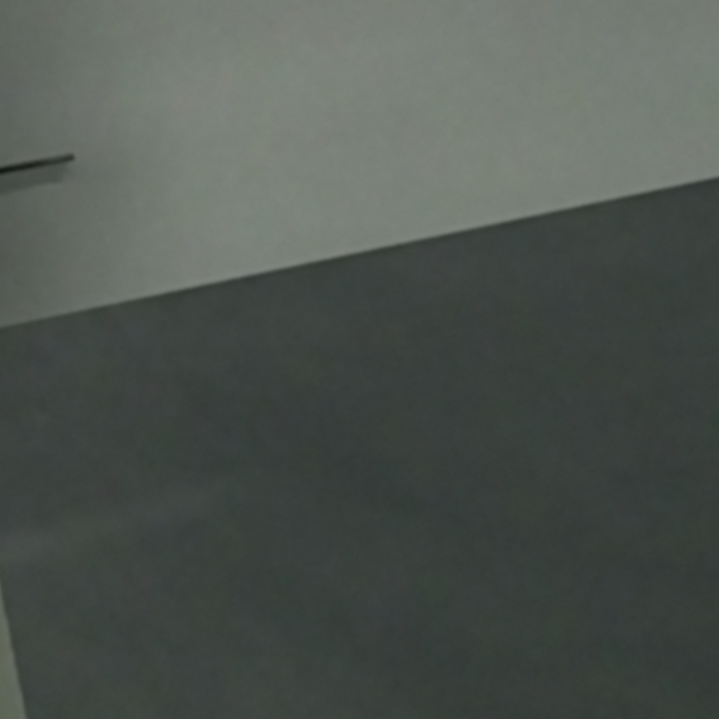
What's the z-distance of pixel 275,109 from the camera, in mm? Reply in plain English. Around 498 millimeters.
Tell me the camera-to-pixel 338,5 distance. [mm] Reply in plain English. Maybe 483 millimeters.
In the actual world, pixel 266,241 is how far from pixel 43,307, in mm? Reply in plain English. Straight line: 67 millimeters.
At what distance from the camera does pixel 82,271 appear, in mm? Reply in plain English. It's 511 millimeters away.
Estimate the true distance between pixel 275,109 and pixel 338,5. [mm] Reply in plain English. About 34 millimeters.
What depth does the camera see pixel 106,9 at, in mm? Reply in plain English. About 461 millimeters.
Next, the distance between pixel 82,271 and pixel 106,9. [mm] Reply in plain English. Estimated: 82 millimeters.
